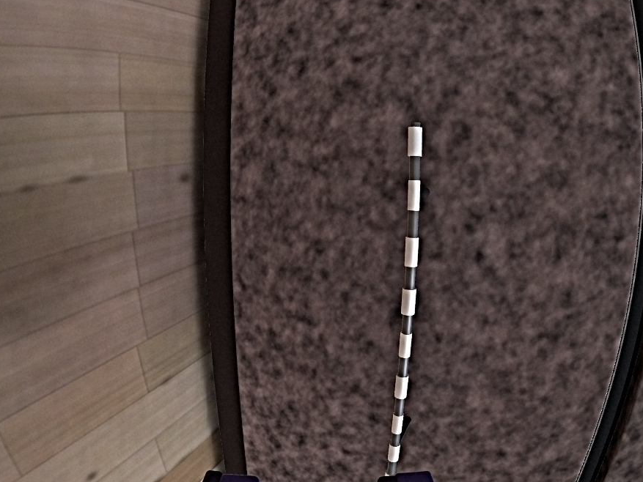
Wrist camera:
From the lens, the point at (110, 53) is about 18 centimeters away.
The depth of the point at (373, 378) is 20 centimeters.
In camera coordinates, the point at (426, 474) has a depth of 11 centimeters.
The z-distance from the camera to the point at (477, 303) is 17 centimeters.
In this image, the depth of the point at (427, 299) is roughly 18 centimeters.
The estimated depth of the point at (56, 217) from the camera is 16 centimeters.
